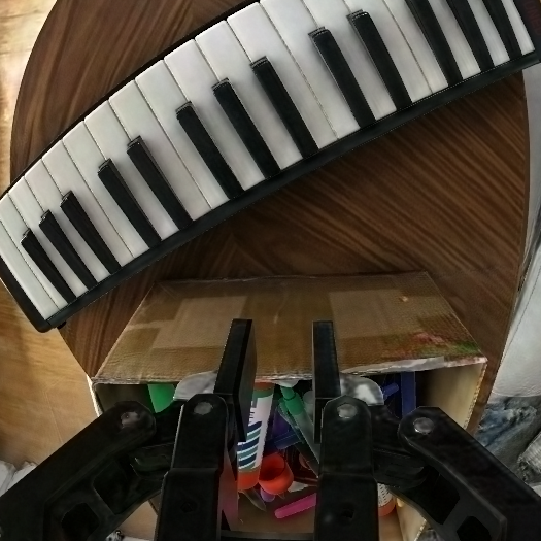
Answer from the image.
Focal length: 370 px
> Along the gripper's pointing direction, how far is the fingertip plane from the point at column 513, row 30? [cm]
In the pointing direction, the distance still to close between the jaws and the point at column 513, row 30 is 9.4 cm.
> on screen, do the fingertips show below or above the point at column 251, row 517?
The fingertips appear above the point at column 251, row 517 in the photo.
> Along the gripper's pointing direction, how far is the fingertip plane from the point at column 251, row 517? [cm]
In the pointing direction, the distance still to close between the jaws and the point at column 251, row 517 is 5.4 cm.
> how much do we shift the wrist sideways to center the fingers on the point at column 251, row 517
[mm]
In the left-right direction, the point at column 251, row 517 is displaced from the claw by 41 mm to the left.
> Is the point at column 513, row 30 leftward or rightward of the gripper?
Compared with the jaws, the point at column 513, row 30 is off to the right.
